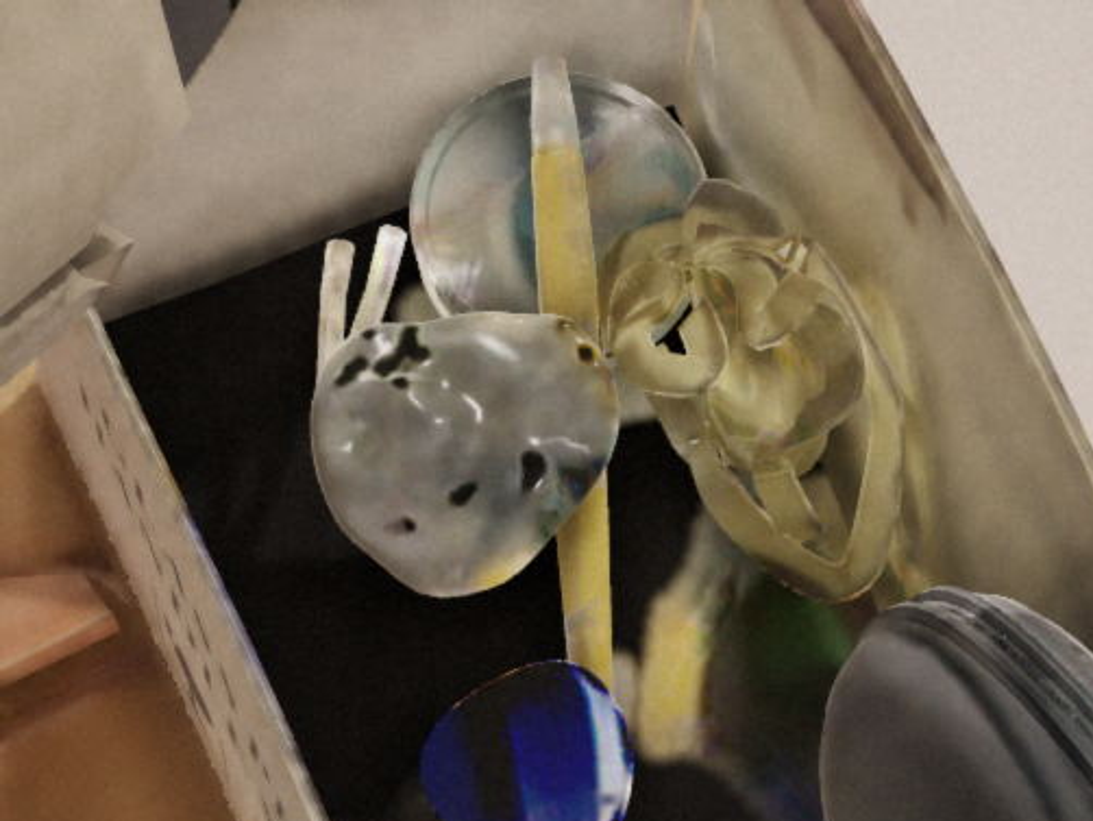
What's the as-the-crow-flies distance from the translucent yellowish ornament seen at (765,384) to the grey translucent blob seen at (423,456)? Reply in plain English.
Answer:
About 4.4 centimeters.
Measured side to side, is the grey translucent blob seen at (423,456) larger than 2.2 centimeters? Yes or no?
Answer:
yes
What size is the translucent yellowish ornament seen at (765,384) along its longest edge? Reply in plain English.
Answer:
I make the translucent yellowish ornament seen at (765,384) about 5.4 centimeters.
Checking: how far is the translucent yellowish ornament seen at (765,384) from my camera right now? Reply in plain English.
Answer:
I'd say 59.6 centimeters.
